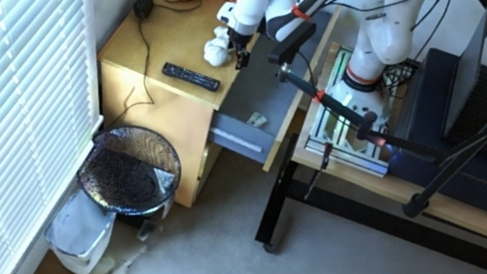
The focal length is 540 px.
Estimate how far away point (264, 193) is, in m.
2.624
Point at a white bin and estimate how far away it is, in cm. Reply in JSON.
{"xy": [78, 241], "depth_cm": 239.4}
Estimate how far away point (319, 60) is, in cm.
265.3
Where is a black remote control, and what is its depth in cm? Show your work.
Position in the image: (166, 70)
Opposite edges: (163, 67), (218, 87)
Apparent size = √((218 − 163)² + (87 − 67)²) = 59 px
Physical size ≈ 20.9 cm
Distance from the camera = focal length × physical size / apparent size = 540 × 20.9 / 59 = 191.3 cm
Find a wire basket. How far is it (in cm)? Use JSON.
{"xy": [172, 150], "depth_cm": 212.4}
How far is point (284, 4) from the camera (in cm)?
157.7
